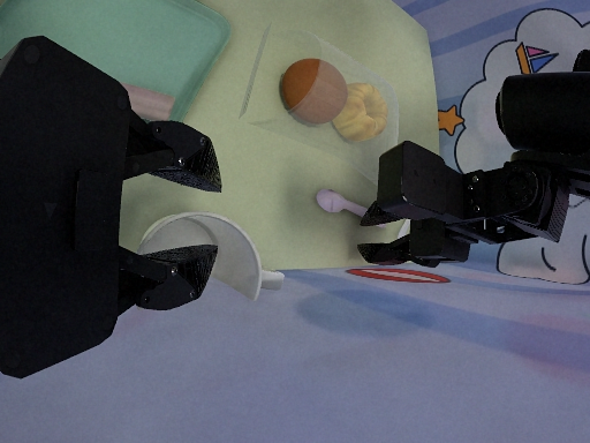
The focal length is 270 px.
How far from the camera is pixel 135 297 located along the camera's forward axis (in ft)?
0.331

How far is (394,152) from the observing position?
0.176 meters

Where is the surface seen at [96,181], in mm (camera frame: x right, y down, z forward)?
(-53, -11, 59)

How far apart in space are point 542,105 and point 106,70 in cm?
40.9

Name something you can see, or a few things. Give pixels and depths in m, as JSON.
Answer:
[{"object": "pink spoon", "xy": [330, 203], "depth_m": 0.374}]

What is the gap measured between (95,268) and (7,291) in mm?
29

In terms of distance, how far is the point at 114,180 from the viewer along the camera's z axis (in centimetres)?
6.8

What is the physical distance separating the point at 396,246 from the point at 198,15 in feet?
1.243

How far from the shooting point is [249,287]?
0.712ft

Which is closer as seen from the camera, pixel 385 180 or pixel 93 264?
pixel 93 264

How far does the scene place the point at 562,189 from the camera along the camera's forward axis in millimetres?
141

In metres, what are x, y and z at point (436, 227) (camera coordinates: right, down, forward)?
(0.140, 0.006, 0.246)

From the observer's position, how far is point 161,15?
23.4cm

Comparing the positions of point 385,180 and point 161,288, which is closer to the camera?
point 161,288

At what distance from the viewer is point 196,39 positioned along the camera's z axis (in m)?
0.261

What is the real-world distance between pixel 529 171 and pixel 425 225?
0.130 m

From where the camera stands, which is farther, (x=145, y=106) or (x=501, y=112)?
(x=145, y=106)

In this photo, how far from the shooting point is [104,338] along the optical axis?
0.063 meters
